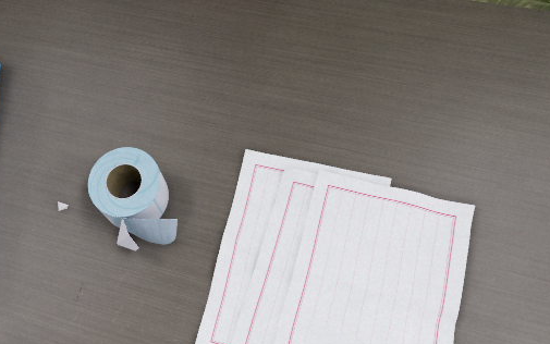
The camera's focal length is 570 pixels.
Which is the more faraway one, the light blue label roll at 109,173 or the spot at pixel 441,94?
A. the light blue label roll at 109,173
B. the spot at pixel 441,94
B

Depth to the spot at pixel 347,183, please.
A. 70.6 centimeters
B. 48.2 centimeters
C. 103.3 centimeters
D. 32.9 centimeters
A

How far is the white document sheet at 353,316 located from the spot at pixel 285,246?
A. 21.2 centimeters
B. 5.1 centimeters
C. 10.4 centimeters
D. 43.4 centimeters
C

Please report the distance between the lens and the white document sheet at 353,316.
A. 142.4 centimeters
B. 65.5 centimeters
B

